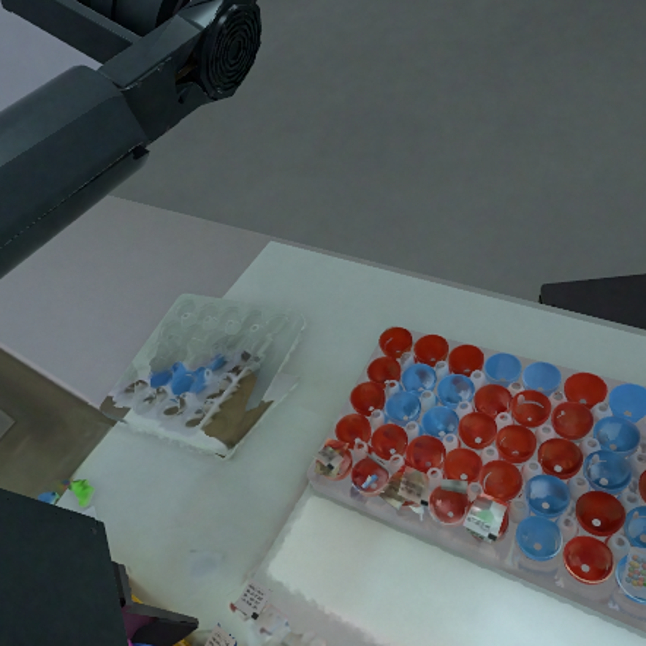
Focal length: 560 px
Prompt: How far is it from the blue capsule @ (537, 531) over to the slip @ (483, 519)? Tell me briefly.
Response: 4.3 cm

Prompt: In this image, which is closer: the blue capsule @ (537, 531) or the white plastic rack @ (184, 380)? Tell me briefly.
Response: I'd say the blue capsule.

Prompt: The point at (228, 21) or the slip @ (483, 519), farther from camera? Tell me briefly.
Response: Looks like the slip @ (483, 519).

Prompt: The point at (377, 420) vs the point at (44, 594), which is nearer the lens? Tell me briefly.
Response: Looks like the point at (44, 594).

